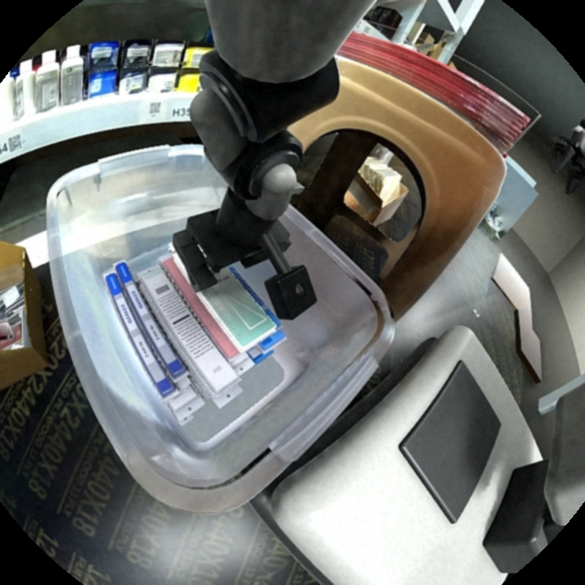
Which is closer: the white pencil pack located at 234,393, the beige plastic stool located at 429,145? the beige plastic stool
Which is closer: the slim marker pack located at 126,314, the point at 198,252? the point at 198,252
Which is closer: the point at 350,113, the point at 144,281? the point at 350,113
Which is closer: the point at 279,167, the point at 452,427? the point at 279,167
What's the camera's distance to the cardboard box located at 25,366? 21.8 centimetres
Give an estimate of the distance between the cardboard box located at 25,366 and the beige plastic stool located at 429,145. 64.0 centimetres
